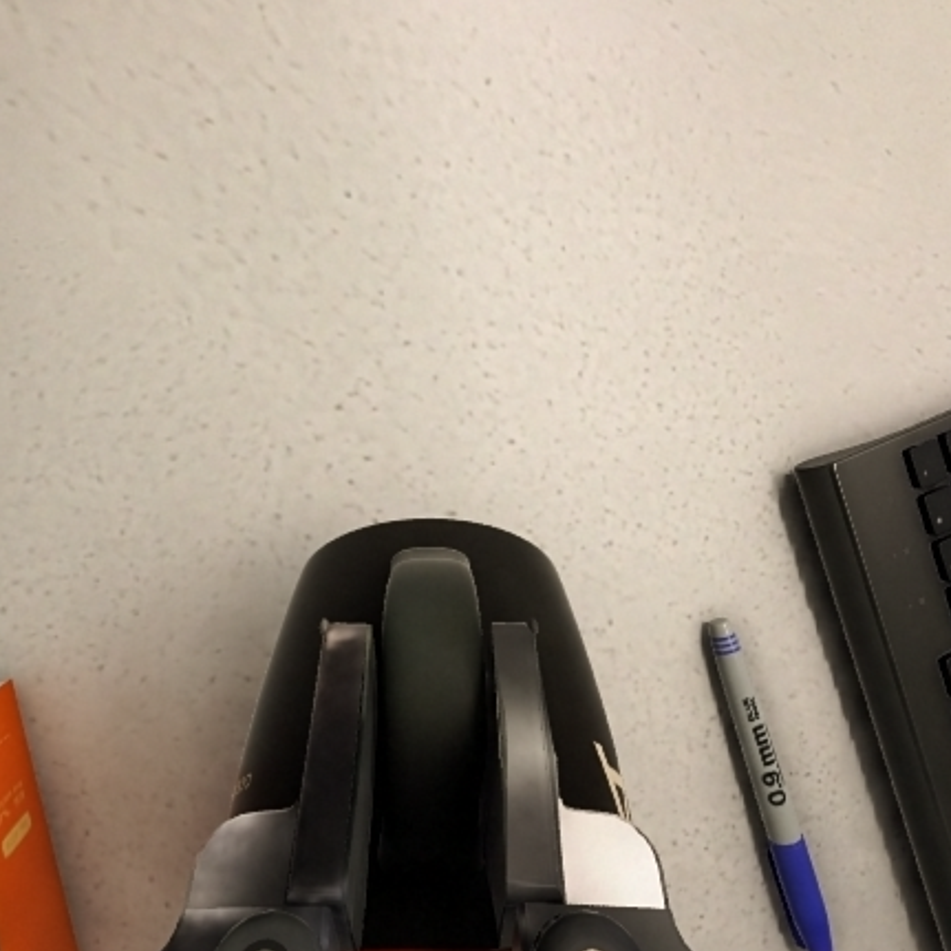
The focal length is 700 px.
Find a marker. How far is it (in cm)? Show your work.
Pixel: (782, 808)
Edges: (715, 617), (788, 844)
Size in pixels = sqrt((788 - 715)^2 + (844 - 617)^2) = 238 px
Physical size ≈ 8.8 cm
Depth = focal length * physical size / size in pixels = 700 * 8.8 / 238 = 25.9 cm
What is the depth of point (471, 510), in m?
0.253
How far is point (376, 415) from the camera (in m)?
0.248
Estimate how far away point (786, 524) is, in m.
0.275
